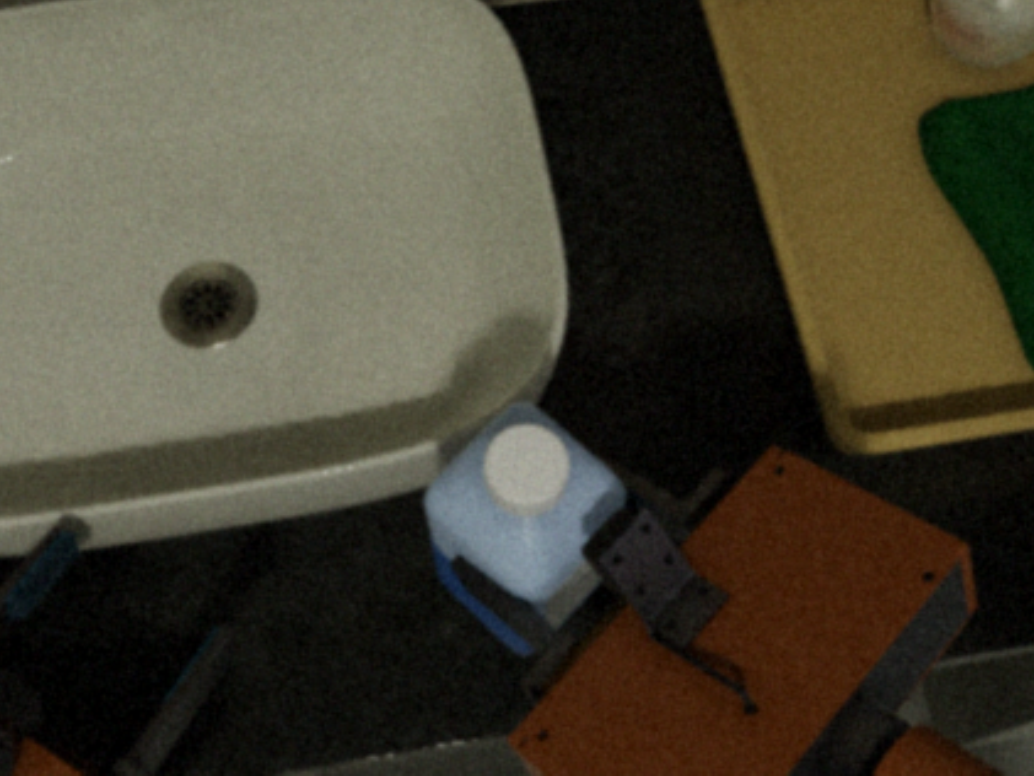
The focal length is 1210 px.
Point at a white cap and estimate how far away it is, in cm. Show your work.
Position in the image: (514, 475)
Edge pixels: (526, 422), (526, 515)
Apparent span = 515 − 422 = 93 px
Real span ≈ 3.6 cm
Distance = focal length × real span ÷ apparent span = 1210 × 3.6 ÷ 93 = 46.8 cm
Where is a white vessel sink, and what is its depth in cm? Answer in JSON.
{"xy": [359, 163], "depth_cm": 83.1}
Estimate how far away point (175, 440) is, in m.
0.747
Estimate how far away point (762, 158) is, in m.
0.779
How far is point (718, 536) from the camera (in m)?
0.467
